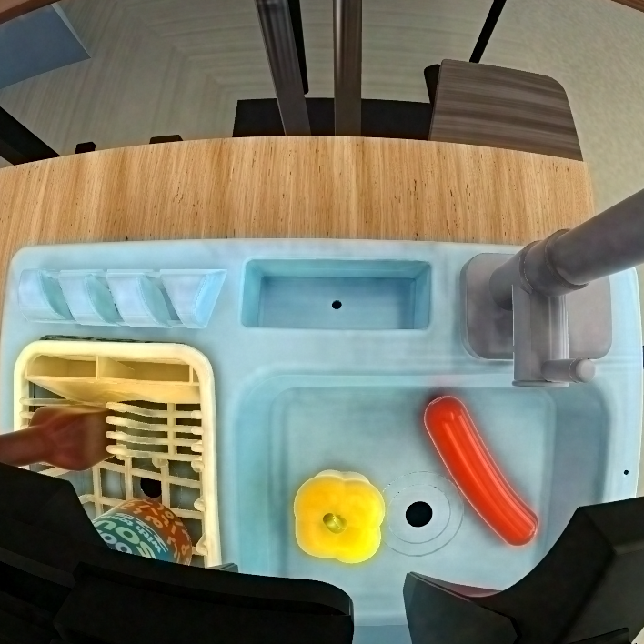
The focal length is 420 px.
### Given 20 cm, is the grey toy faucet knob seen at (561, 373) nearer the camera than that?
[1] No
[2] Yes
2

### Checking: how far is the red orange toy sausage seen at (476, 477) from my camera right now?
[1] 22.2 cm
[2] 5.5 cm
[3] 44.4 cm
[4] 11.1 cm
1

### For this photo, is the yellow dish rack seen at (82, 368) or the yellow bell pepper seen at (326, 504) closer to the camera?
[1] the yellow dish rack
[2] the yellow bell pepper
2

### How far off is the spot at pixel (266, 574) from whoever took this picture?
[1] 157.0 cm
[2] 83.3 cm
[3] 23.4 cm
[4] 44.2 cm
3

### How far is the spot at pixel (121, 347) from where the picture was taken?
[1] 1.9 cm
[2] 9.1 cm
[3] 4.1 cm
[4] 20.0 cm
4

